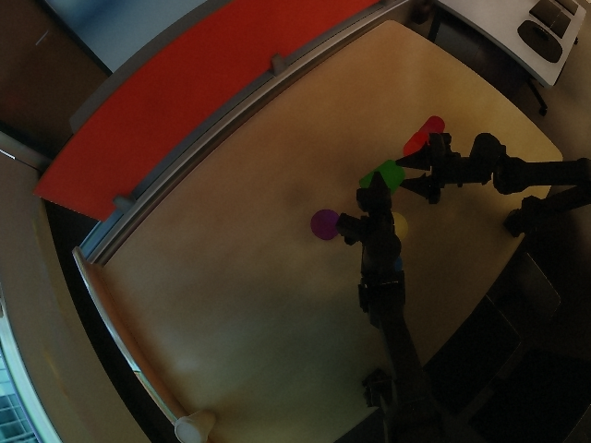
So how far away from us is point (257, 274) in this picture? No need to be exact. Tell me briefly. Estimated at 30 inches.
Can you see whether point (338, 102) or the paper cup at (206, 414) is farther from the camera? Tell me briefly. Point (338, 102) lies farther out.
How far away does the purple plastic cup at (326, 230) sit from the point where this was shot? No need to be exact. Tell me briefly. The camera is 30 inches from the purple plastic cup at (326, 230).
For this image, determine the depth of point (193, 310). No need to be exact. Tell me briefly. Roughly 30 inches.
